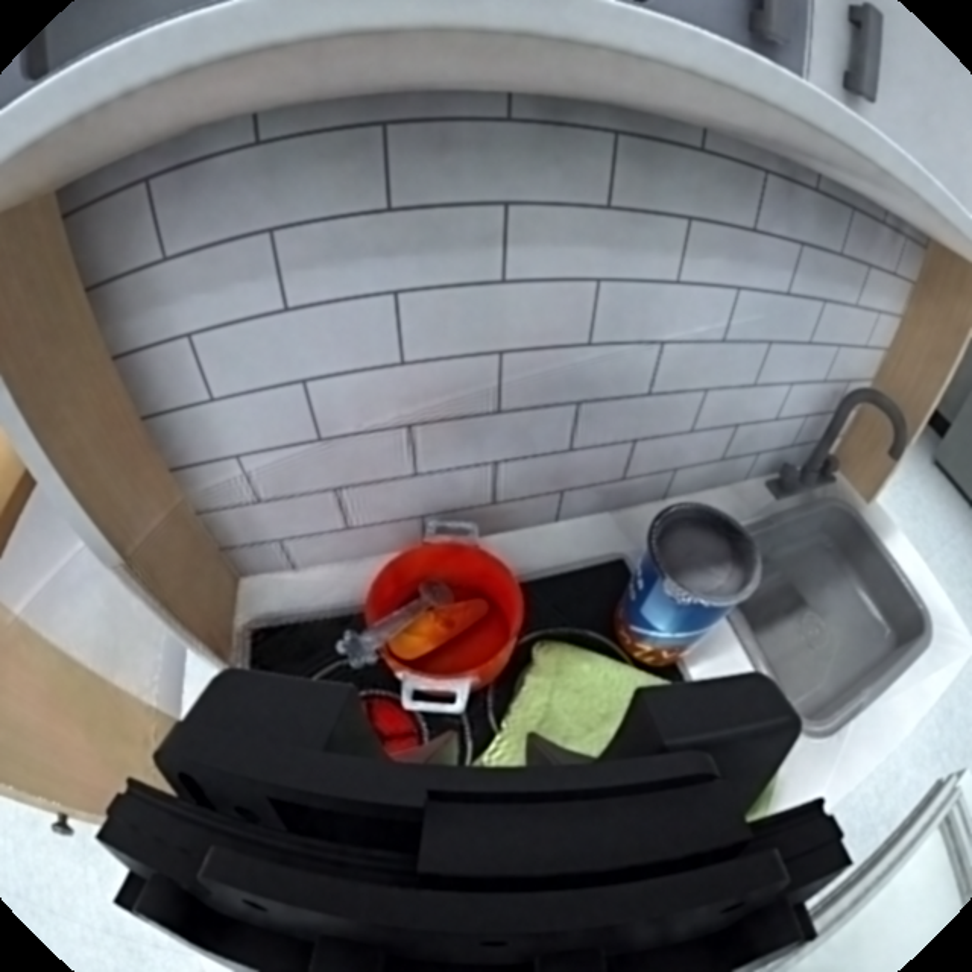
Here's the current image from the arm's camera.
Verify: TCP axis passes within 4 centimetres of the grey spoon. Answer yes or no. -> no
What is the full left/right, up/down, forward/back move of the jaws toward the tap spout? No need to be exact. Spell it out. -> thirty-two centimetres to the right, twelve centimetres up, seventeen centimetres forward
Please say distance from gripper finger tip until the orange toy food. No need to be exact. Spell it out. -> ten centimetres
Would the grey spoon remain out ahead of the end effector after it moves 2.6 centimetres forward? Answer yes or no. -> yes
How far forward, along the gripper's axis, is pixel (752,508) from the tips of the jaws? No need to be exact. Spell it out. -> twenty-two centimetres
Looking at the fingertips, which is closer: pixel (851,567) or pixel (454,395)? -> pixel (454,395)
